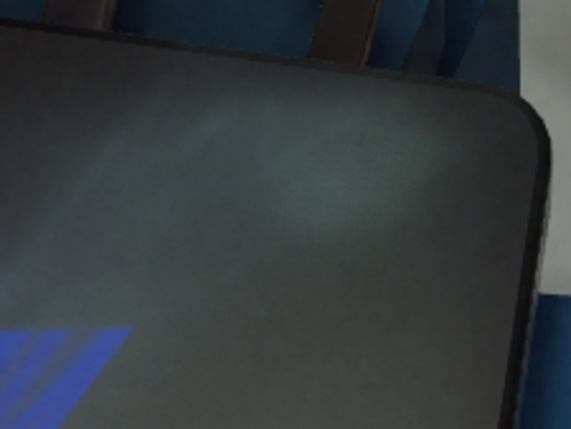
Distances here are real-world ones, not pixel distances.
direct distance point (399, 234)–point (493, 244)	2.0 cm.
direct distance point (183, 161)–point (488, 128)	6.5 cm.
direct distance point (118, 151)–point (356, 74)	5.3 cm.
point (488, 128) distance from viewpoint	47.1 cm.
